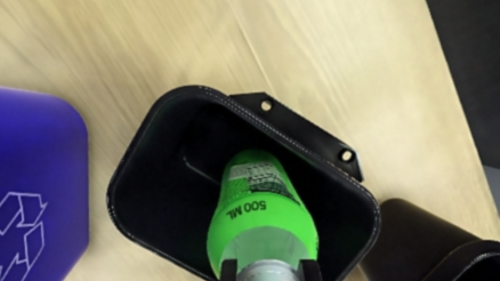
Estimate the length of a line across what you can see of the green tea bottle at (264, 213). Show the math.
Real size ≈ 5.6 cm
Edge pixels: (213, 216), (309, 212)
Apparent size = sqrt((309 - 213)^2 + (216 - 212)^2) = 96 px
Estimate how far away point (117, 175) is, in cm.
18.2
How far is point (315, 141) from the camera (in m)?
0.18
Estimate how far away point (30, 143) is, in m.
0.23
